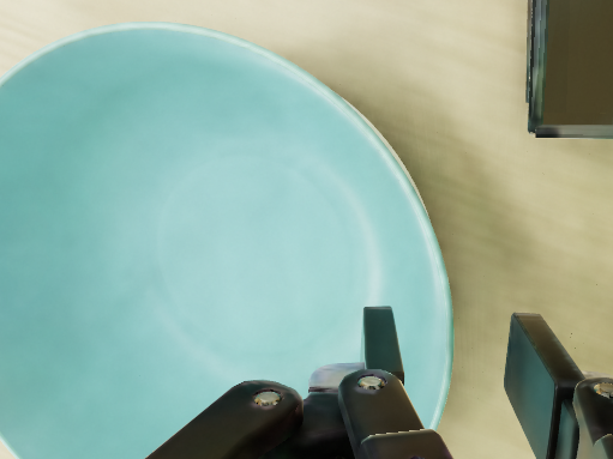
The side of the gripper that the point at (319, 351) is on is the left.
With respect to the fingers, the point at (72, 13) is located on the left.
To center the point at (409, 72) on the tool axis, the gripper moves 0.002 m left and 0.062 m up.
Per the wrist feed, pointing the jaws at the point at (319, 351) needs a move down.
